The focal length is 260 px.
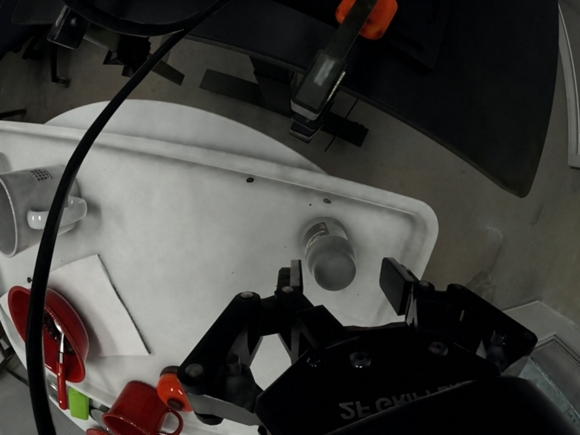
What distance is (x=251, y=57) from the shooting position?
37.4cm

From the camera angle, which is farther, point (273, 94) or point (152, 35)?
point (273, 94)

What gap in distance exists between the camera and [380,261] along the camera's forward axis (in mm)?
243

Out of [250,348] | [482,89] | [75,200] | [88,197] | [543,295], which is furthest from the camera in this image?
[543,295]

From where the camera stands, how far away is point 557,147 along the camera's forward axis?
2.863 feet

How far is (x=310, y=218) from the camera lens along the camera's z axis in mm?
233

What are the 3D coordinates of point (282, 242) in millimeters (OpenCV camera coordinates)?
(-7, 23, 238)

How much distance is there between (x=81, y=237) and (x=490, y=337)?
14.50 inches

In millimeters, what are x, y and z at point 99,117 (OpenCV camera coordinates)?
(-70, -37, 74)

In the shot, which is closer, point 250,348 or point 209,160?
point 250,348

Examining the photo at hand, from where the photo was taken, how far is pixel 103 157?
219 millimetres

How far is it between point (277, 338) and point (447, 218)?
0.999 m

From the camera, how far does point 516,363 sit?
2.47 inches

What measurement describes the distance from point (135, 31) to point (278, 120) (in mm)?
881

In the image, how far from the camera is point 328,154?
92.7 centimetres

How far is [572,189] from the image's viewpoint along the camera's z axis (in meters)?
0.925

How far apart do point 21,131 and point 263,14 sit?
314 millimetres
